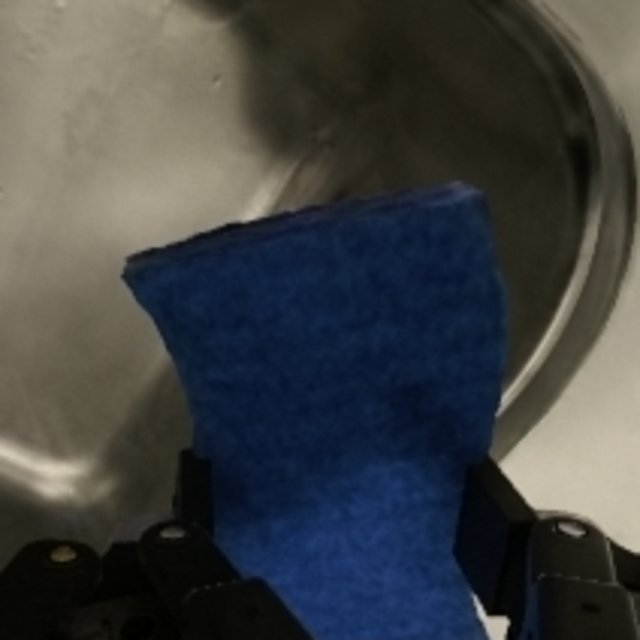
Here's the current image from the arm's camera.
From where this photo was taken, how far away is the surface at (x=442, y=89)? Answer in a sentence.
The distance between the lens and the surface at (x=442, y=89) is 33.1 centimetres.

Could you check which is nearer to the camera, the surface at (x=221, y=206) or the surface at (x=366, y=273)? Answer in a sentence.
When the surface at (x=221, y=206) and the surface at (x=366, y=273) are compared by distance to the camera, the closer is the surface at (x=366, y=273).

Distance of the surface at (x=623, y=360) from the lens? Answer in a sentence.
Looking through the camera, the surface at (x=623, y=360) is about 24.9 centimetres away.

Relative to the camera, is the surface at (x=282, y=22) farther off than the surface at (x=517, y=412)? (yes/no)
Yes

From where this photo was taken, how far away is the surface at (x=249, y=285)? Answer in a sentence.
The camera's distance to the surface at (x=249, y=285) comes out to 14.5 centimetres.

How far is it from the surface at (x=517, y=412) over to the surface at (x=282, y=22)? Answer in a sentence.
The Euclidean distance from the surface at (x=517, y=412) to the surface at (x=282, y=22) measures 24.4 centimetres.

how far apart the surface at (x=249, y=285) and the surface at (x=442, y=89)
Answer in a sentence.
The surface at (x=442, y=89) lies at a distance from the surface at (x=249, y=285) of about 21.0 centimetres.

